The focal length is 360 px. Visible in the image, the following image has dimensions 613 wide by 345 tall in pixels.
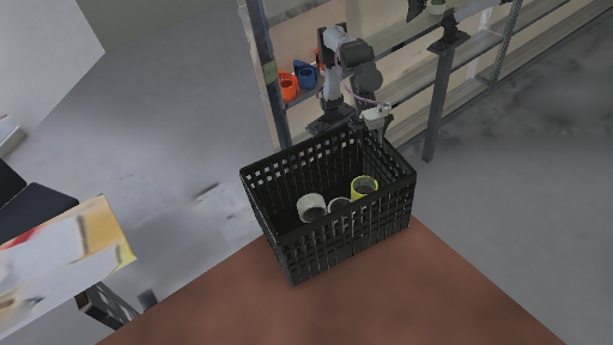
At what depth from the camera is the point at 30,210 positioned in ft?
6.528

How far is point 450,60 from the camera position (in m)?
1.887

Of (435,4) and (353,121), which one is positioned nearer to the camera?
(353,121)

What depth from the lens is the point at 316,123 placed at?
59.70 inches

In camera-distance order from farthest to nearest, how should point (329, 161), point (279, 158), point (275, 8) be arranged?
point (275, 8)
point (329, 161)
point (279, 158)

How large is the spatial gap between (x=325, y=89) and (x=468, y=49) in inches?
61.07

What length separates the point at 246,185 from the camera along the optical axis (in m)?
1.064

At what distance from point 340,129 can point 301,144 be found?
142mm

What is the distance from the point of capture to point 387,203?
3.407 feet

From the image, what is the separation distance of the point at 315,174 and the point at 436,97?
1.144 m

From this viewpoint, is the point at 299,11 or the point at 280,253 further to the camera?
the point at 299,11

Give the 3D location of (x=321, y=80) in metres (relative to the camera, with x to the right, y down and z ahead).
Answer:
(0.071, -0.436, 1.734)

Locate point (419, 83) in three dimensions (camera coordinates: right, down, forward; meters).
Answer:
(0.703, -0.554, 2.262)

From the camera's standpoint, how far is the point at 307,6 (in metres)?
1.423

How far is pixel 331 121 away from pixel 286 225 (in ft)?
1.624

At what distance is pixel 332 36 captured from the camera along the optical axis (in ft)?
3.510

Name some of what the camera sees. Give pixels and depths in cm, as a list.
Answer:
- blue tape dispenser (302,74): 171.8 cm
- yellow tape roll (356,183): 126.2 cm

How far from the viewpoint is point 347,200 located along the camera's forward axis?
1249 mm
